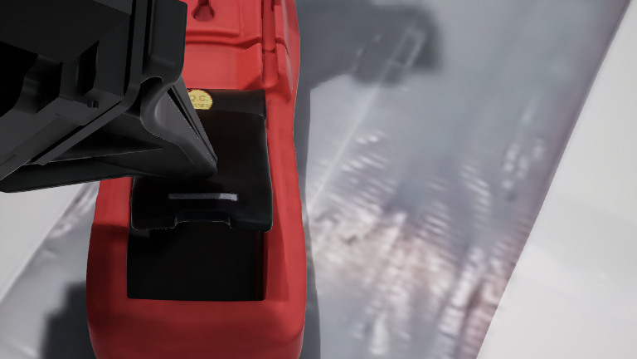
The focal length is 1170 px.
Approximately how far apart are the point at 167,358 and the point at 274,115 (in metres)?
0.107

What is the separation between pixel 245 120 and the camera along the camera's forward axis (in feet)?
1.462

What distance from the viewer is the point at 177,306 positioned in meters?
0.405

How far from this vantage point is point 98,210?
43.2 centimetres

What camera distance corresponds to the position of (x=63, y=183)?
1.194 ft

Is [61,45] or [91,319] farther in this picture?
[91,319]

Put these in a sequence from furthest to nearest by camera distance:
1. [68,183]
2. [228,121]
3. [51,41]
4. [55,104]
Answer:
1. [228,121]
2. [68,183]
3. [55,104]
4. [51,41]

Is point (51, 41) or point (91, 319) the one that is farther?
point (91, 319)

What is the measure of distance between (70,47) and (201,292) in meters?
0.197

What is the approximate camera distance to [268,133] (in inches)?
17.90

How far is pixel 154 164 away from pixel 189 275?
2.19 inches

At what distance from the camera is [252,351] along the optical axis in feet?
1.345

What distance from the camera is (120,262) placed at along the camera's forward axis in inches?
16.24

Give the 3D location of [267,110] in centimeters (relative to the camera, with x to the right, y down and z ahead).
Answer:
(-2.0, -2.7, 46.0)

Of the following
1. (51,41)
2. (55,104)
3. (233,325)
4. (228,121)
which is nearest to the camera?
(51,41)

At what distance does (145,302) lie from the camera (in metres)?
0.404

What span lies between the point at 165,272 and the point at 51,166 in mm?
72

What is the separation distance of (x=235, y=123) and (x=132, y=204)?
0.225ft

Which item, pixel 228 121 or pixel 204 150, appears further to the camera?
pixel 228 121

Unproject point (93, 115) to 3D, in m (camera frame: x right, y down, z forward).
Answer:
(-0.053, -0.015, 0.279)

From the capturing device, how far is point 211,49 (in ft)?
1.537

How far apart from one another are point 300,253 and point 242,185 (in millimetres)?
41

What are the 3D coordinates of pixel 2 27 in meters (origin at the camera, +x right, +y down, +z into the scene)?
(-0.059, -0.029, 0.221)
